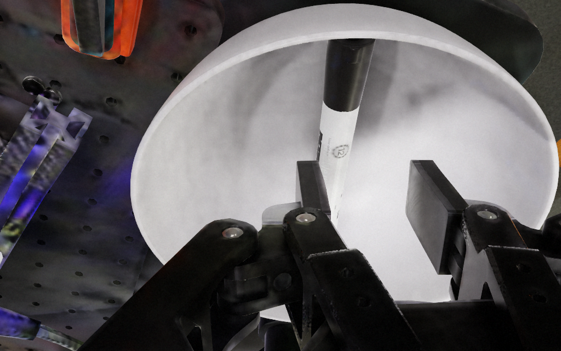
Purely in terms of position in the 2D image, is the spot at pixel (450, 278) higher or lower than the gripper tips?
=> Lower
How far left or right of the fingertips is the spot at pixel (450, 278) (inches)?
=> 2.3 to the right
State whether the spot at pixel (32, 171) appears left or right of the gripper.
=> left
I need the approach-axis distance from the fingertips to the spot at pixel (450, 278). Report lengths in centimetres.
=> 4.9
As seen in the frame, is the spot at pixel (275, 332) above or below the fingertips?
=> Below
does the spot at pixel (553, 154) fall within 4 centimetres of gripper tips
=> No
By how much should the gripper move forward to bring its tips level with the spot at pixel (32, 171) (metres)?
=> 0.073
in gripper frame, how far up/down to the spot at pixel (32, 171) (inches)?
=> 1.0 down
